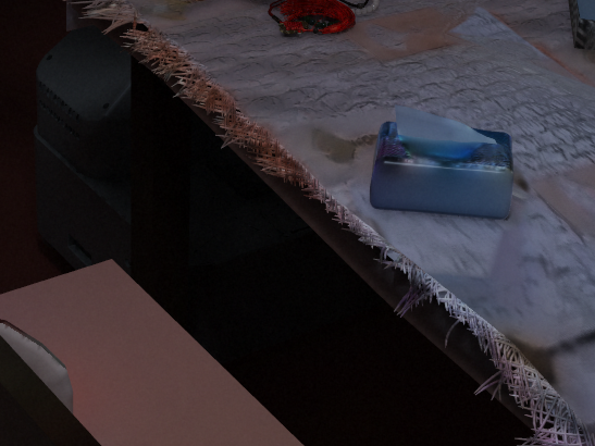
Depth estimate for the red knot tassel charm at 317,2, please. (Unit: feet) -> 6.7
Camera distance of the blue tissue pack at 465,172, in feet? -> 5.4
Distance from the red knot tassel charm at 317,2 to the blue tissue pack at 465,172, in feet? -> 1.5
Compute the depth of pixel 578,410 in camera coordinates. (Unit: feet) -> 4.7
Depth reading at pixel 428,264, in feet? -> 5.3
How far apart are pixel 193,251 and pixel 428,264 in real space, point to point, in feet? -> 3.1
Estimate the distance from the camera to pixel 129,279. (Unit: feet) -> 6.8
